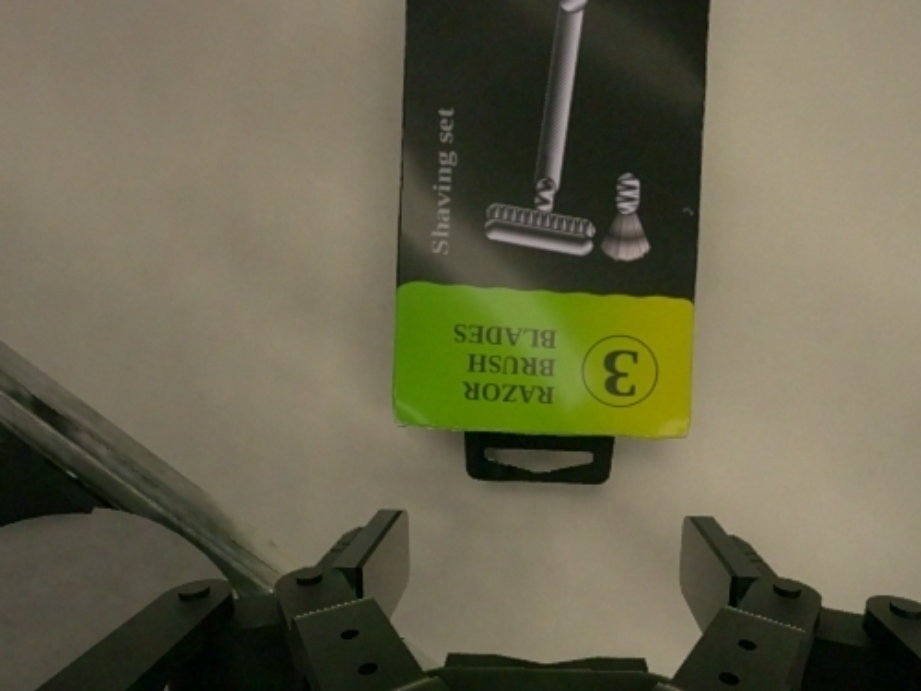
Distance from the fingertips to the spot at (347, 374): 0.127 m.
The Euclidean distance from the gripper fingertips to the spot at (223, 474) is 0.159 m.
